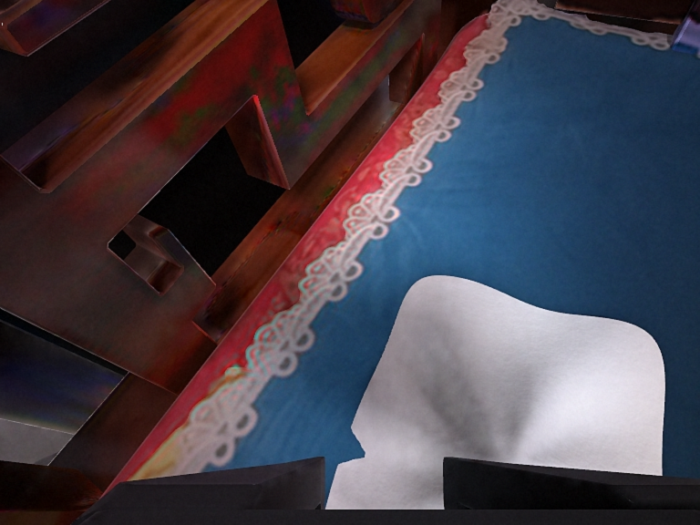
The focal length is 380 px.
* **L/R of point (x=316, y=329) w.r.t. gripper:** left
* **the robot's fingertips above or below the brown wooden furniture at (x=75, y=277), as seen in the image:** below
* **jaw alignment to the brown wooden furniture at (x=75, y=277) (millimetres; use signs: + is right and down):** (-109, -60)
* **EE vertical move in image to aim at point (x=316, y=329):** up
